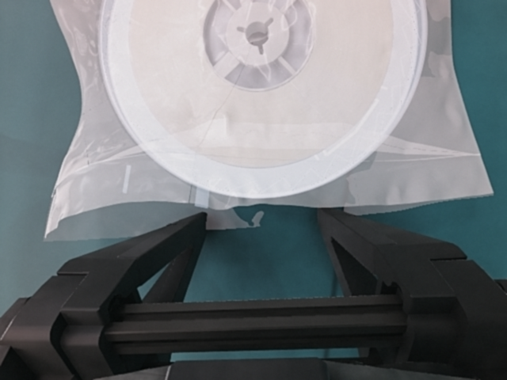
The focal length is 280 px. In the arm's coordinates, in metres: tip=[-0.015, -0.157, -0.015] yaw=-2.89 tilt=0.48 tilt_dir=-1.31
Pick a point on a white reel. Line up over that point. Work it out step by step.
White reel: pixel (420, 11)
Spot straight below the gripper: (260, 217)
Offset right in the picture ≈ 0.090 m
Offset up in the picture ≈ 0.107 m
Picture right, in the arm's axes = (cos(yaw), sin(yaw)) = (cos(-2.89), sin(-2.89)) = (-0.969, -0.249)
Picture up, in the arm's axes = (-sin(yaw), cos(yaw)) = (0.249, -0.969)
Move = offset right · picture right + offset up · picture up = 0.090 · (-0.969, -0.249) + 0.107 · (0.249, -0.969) = (-0.061, -0.126) m
Goal = tip + move = (-0.015, -0.157) + (-0.061, -0.126) = (-0.076, -0.283) m
Length of the move = √((-0.061)² + (-0.126)²) = 0.140 m
Lined up to begin with (within 0.02 m)? 0.140 ≥ 0.02, so no
